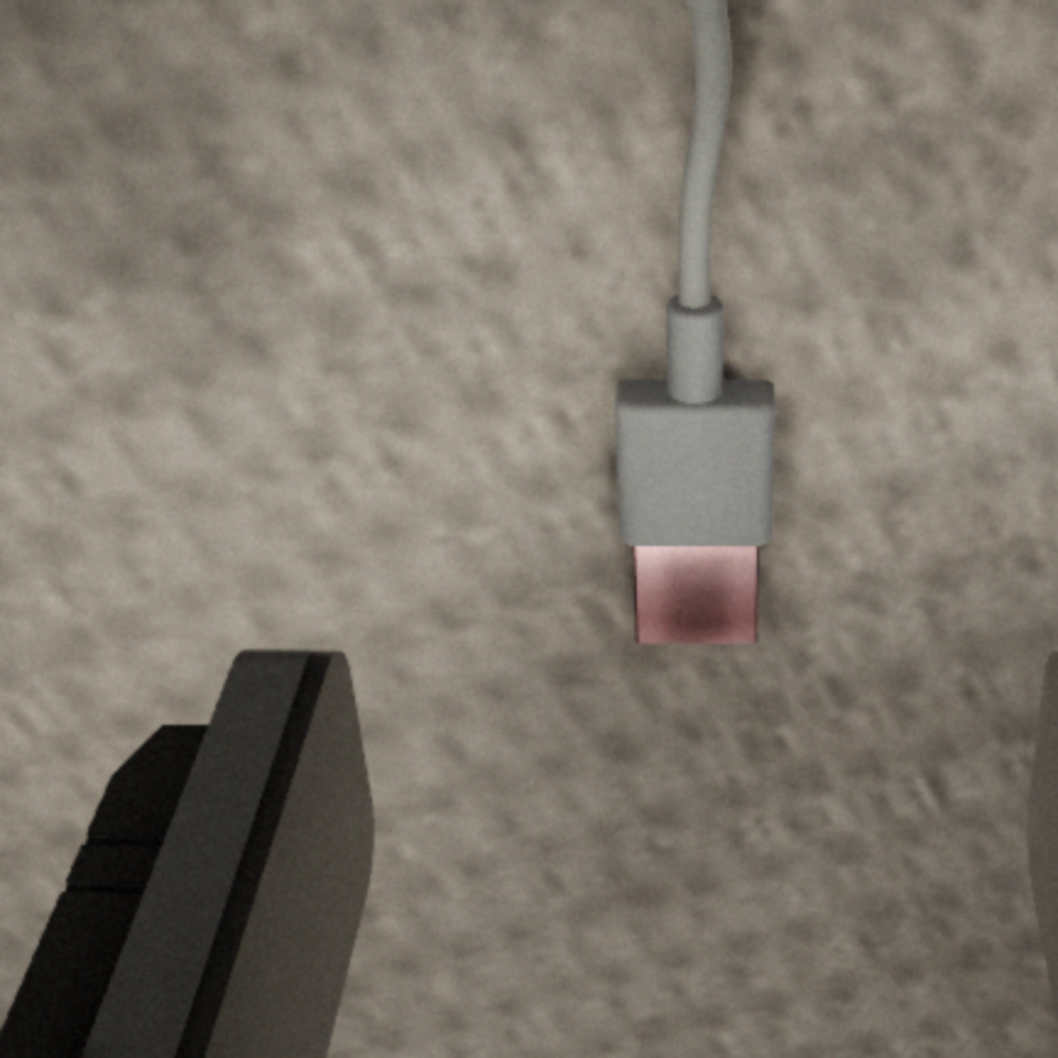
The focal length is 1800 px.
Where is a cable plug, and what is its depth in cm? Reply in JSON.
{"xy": [709, 454], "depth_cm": 16.3}
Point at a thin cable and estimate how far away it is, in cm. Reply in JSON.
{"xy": [716, 37], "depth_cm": 13.8}
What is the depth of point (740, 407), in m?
0.161
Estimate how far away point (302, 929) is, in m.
0.116
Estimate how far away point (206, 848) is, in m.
0.109
